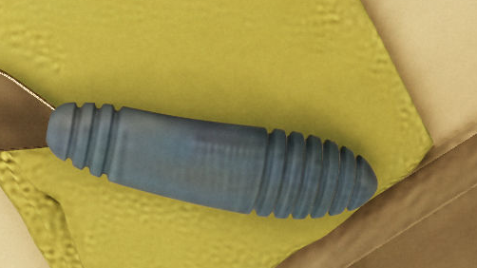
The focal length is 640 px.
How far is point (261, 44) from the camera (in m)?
0.17
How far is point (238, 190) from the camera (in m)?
0.15
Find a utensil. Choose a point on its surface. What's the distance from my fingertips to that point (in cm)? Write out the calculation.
Where the fingertips would meet: pixel (225, 81), depth ≈ 8.0 cm
Utensil: pixel (213, 166), depth ≈ 15.2 cm
Forward = object depth - fingertip depth = 15.2 - 8.0 = 7.2 cm
Right of the fingertips ≈ -0.3 cm
Down from the fingertips ≈ 2.4 cm
Straight-line distance = √(forward² + right² + down²) = √(7.2² + (-0.3)² + 2.4²) = 7.6 cm
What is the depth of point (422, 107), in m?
0.18
